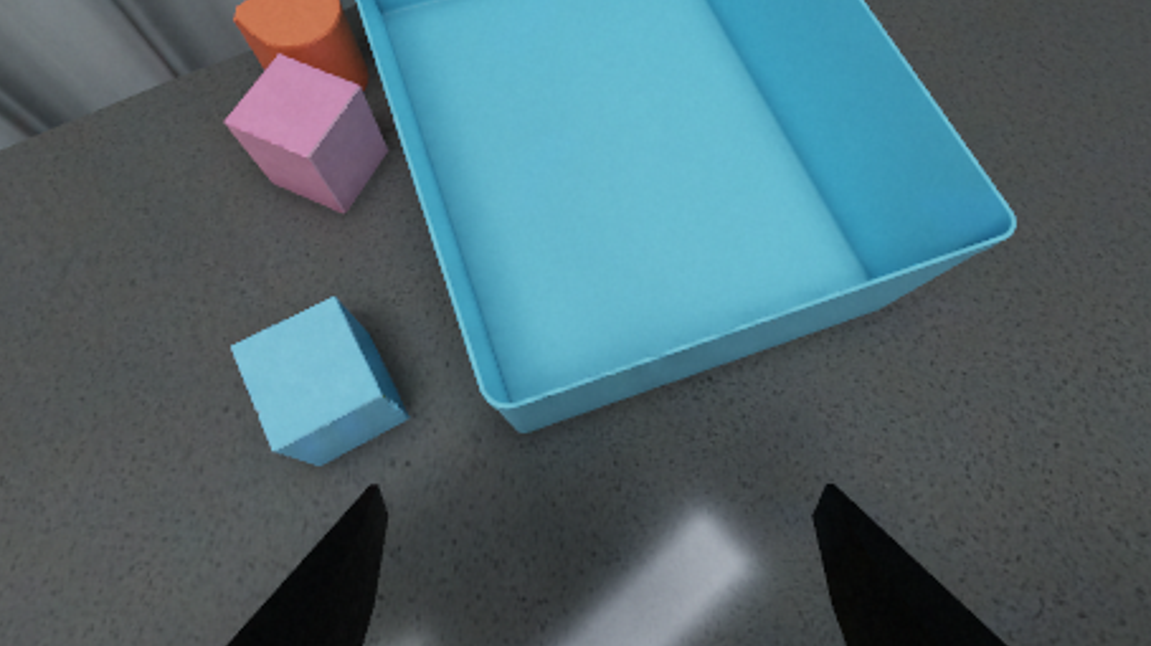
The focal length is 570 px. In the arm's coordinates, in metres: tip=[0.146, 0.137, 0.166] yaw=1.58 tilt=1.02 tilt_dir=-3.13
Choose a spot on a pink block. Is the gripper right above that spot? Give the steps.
Pink block: pixel (290, 133)
Where the gripper would land: (574, 529)
Offset right in the image: about -0.157 m
Offset up in the image: about 0.205 m
Image right, in the arm's axes = (cos(yaw), sin(yaw)) = (cos(1.58), sin(1.58)) = (-0.009, 1.000)
Image up, in the arm's axes = (-sin(yaw), cos(yaw)) = (-1.000, -0.009)
Move = offset right * image right + offset up * image up = -0.157 * (-0.009, 1.000) + 0.205 * (-1.000, -0.009) = (-0.204, -0.159) m
Goal = tip + move = (0.146, 0.137) + (-0.204, -0.159) = (-0.058, -0.022) m
Length of the move = sqrt((-0.204)^2 + (-0.159)^2) = 0.259 m
Lined up (within 0.02 m)? 0.259 >= 0.02, so no
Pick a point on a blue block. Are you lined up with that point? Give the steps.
Blue block: pixel (320, 361)
Where the gripper would land: (574, 529)
Offset right in the image: about -0.123 m
Offset up in the image: about 0.075 m
Image right, in the arm's axes = (cos(yaw), sin(yaw)) = (cos(1.58), sin(1.58)) = (-0.009, 1.000)
Image up, in the arm's axes = (-sin(yaw), cos(yaw)) = (-1.000, -0.009)
Move = offset right * image right + offset up * image up = -0.123 * (-0.009, 1.000) + 0.075 * (-1.000, -0.009) = (-0.074, -0.124) m
Goal = tip + move = (0.146, 0.137) + (-0.074, -0.124) = (0.072, 0.013) m
Length of the move = sqrt((-0.074)^2 + (-0.124)^2) = 0.144 m
Lined up (within 0.02 m)? 0.144 >= 0.02, so no
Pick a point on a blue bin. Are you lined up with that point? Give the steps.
Blue bin: pixel (744, 176)
Where the gripper would land: (574, 529)
Offset right in the image: about 0.110 m
Offset up in the image: about 0.218 m
Image right, in the arm's axes = (cos(yaw), sin(yaw)) = (cos(1.58), sin(1.58)) = (-0.009, 1.000)
Image up, in the arm's axes = (-sin(yaw), cos(yaw)) = (-1.000, -0.009)
Move = offset right * image right + offset up * image up = 0.110 * (-0.009, 1.000) + 0.218 * (-1.000, -0.009) = (-0.219, 0.108) m
Goal = tip + move = (0.146, 0.137) + (-0.219, 0.108) = (-0.073, 0.245) m
Length of the move = sqrt((-0.219)^2 + 0.108^2) = 0.244 m
Lined up (within 0.02 m)? 0.244 >= 0.02, so no
